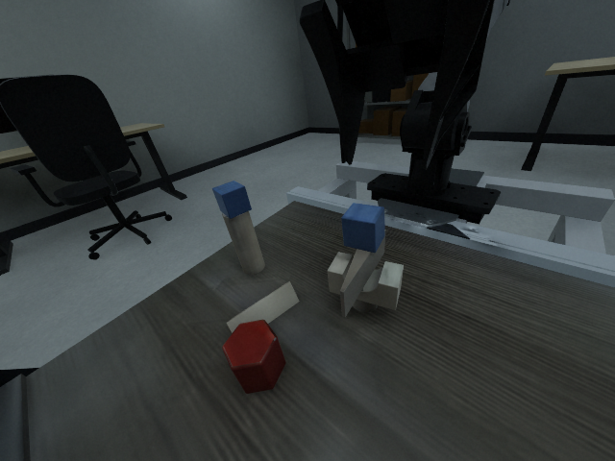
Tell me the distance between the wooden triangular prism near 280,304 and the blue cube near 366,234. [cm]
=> 12.3
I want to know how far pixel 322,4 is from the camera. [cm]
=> 15.9
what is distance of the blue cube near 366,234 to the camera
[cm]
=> 19.3
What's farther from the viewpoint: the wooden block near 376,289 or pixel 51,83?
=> pixel 51,83
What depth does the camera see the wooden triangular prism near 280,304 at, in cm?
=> 25.0
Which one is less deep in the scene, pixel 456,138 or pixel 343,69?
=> pixel 343,69
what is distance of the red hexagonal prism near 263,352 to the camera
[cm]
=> 17.5
